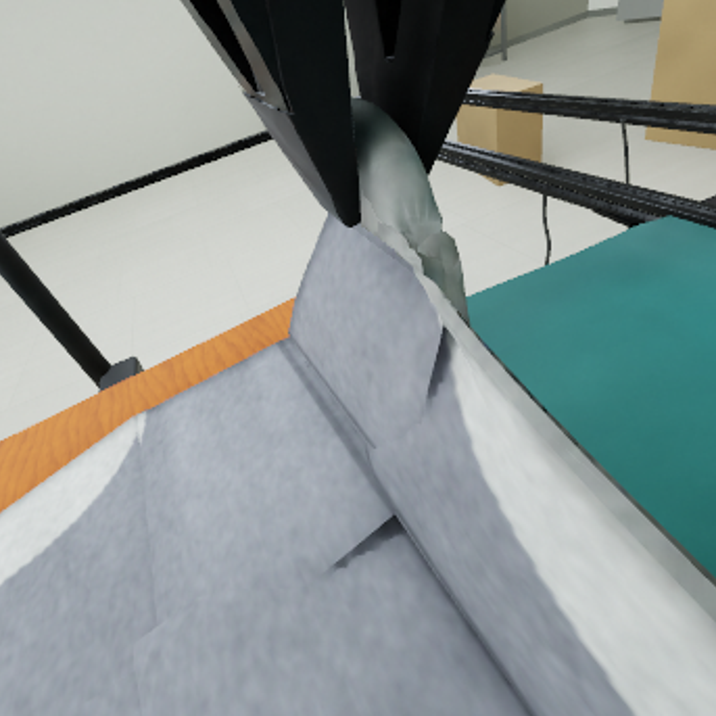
depth order the spot at pixel 466,535 vs the spot at pixel 153,604 - farther	the spot at pixel 153,604
lens-to-spot at pixel 466,366 distance	7.8 cm
foreground pick, the spot at pixel 97,573 vs the spot at pixel 264,698	the spot at pixel 264,698
front-most of the spot at pixel 266,456, the spot at pixel 353,1	the spot at pixel 353,1
the spot at pixel 97,573 distance from the spot at pixel 266,456	5.6 cm
